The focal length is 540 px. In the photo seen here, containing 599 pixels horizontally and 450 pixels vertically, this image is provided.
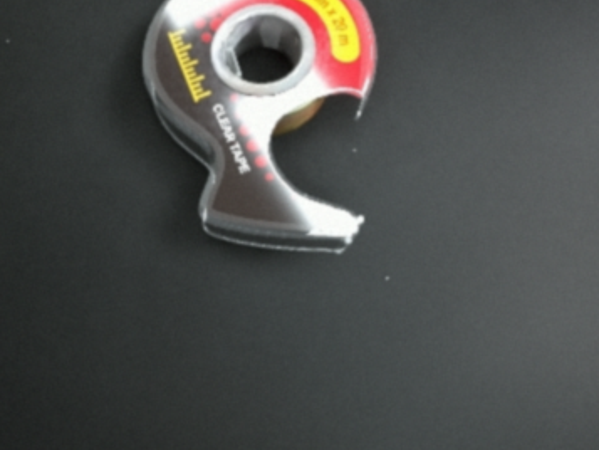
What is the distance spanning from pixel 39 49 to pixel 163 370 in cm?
11.4

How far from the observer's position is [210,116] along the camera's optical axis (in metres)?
0.149

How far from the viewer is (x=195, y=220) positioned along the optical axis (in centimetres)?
15.8

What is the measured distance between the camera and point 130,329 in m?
0.150

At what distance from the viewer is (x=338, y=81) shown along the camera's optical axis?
0.153 meters

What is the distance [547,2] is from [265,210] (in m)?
0.113

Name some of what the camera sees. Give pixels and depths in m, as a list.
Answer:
- clear tape dispenser (213, 10): 0.157 m

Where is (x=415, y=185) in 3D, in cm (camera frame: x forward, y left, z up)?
(16.3, -3.3, 1.2)

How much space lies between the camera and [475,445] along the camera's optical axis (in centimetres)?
14.7

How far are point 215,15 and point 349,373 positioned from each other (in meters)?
0.109

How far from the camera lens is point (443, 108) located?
169 millimetres

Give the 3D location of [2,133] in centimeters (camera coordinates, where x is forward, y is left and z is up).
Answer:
(16.3, 9.6, 3.0)

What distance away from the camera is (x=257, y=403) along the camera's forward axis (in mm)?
147

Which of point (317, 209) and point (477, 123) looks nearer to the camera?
point (317, 209)

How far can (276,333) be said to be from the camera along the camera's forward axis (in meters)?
0.152

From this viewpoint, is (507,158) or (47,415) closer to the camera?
(47,415)

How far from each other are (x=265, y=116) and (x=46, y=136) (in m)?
0.073
